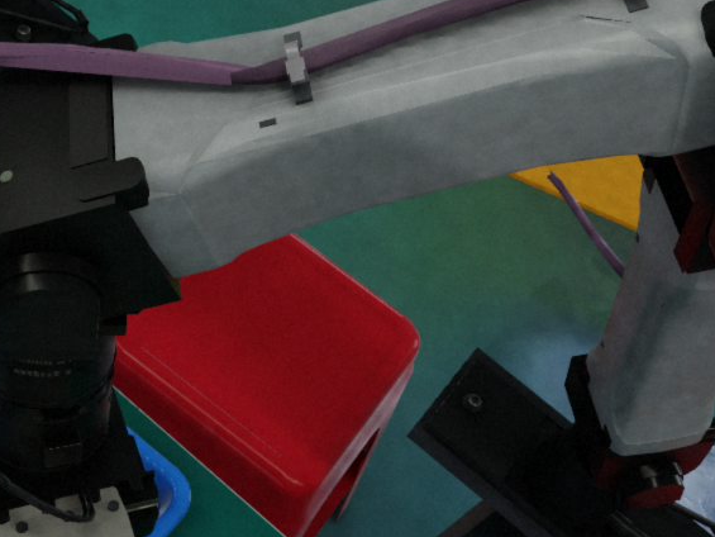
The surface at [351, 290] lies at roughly 1005 millimeters from the camera.
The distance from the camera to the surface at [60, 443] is 371 millimeters.
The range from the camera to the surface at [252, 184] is 278 millimeters.
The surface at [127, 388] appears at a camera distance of 883 millimeters.
